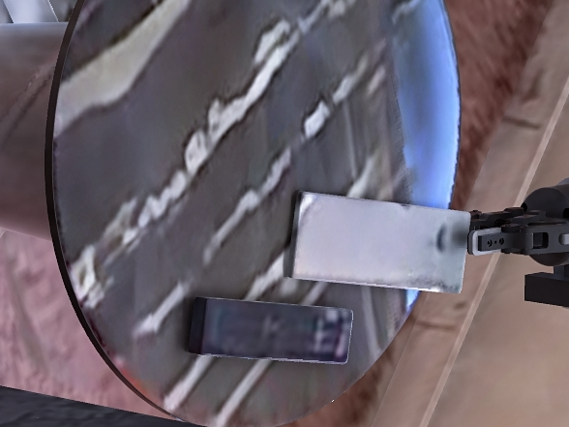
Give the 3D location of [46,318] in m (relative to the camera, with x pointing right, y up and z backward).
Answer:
(-0.241, -0.106, -3.258)

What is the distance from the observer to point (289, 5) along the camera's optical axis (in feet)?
8.962

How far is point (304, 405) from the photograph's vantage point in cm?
279.6

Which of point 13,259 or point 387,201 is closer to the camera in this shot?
point 387,201

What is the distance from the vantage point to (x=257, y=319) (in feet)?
8.912

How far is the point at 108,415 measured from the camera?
2.290m

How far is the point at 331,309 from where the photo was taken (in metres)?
2.783

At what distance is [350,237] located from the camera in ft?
9.202

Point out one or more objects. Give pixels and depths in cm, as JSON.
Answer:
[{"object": "white case", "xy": [393, 260], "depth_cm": 284.9}, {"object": "black remote control", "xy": [294, 343], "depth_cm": 275.3}]

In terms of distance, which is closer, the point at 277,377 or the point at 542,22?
the point at 277,377

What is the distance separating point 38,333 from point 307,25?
63.5 cm

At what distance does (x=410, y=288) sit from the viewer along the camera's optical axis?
287.0cm

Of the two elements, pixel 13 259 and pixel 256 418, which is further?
pixel 13 259

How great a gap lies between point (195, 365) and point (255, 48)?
0.890 feet

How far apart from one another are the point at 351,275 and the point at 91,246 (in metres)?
0.307

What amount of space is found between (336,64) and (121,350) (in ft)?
1.104

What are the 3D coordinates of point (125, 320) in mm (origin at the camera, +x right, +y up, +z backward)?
(-130, -88, -2629)

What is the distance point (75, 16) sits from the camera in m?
2.559
